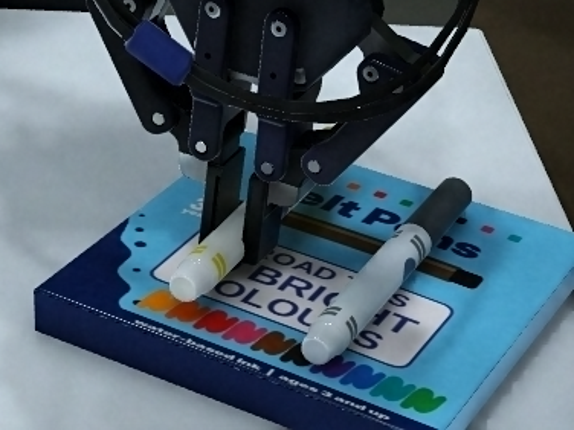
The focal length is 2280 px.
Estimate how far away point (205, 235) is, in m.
0.850
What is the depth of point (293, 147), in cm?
82.2
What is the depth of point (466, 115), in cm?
103.6
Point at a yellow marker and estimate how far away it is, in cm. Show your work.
Position in the image: (200, 266)
Edges: (201, 241), (230, 269)
Size in pixels = √((230 − 201)² + (269 − 241)²) = 40 px
True size ≈ 1.5 cm
Depth = focal length × true size / size in pixels = 2280 × 1.5 / 40 = 85.5 cm
